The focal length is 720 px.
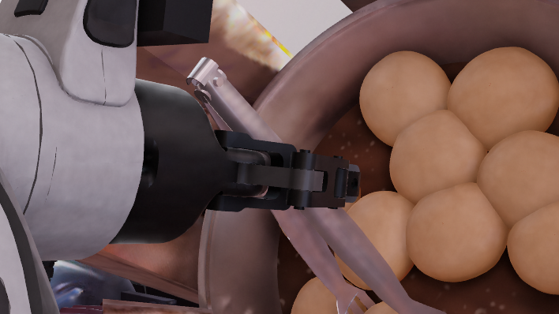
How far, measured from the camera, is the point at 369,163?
0.610 meters

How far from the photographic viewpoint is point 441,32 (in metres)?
0.587

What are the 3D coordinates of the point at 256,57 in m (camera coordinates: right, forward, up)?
(-0.022, 0.667, 0.092)

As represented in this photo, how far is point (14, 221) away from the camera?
195mm

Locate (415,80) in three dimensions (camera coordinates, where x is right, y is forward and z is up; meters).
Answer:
(0.108, 0.578, 0.061)

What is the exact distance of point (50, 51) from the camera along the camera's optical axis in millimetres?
263

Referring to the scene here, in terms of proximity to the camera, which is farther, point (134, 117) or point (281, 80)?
point (281, 80)

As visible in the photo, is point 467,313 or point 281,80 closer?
point 467,313

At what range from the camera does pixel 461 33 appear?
57.7 centimetres

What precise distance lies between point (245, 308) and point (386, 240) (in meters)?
0.141

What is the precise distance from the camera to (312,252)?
0.483 metres

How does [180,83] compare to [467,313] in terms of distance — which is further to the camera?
[180,83]

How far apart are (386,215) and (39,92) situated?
351 millimetres

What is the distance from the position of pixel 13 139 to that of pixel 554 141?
38.1cm

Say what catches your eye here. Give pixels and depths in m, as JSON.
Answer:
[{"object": "smooth rounded brown food", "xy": [443, 147], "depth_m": 0.539}]

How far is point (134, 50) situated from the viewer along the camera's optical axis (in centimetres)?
28.4

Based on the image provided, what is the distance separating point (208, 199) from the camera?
0.320 meters

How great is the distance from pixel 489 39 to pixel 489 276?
0.183 metres
